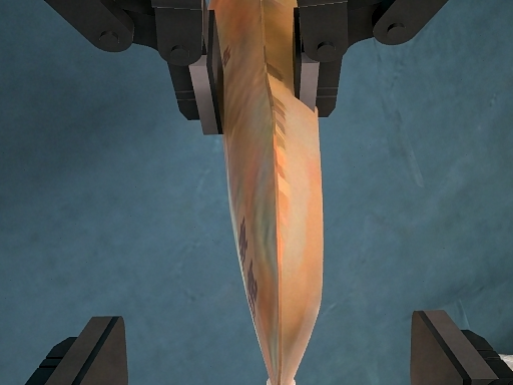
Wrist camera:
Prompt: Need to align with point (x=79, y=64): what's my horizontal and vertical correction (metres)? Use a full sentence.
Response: Before approaching point (x=79, y=64), the arm must first move 0.105 meters left and 0.071 meters up.

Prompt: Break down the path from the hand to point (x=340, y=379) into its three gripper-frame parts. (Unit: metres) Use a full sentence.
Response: The three-part move needed to put the fingertips on point (x=340, y=379) is 0.056 meters right, 0.149 meters down and 0.266 meters forward.

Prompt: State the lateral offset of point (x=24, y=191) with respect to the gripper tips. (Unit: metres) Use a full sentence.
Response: With respect to the gripper tips, the lateral displacement of point (x=24, y=191) is 0.133 meters left.

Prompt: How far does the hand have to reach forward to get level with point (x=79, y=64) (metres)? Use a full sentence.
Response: Only counting the approach direction, point (x=79, y=64) is forward of the fingertip plane by 0.217 meters.

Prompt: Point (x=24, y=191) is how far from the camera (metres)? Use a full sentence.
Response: The distance between the camera and point (x=24, y=191) comes out to 0.344 meters.

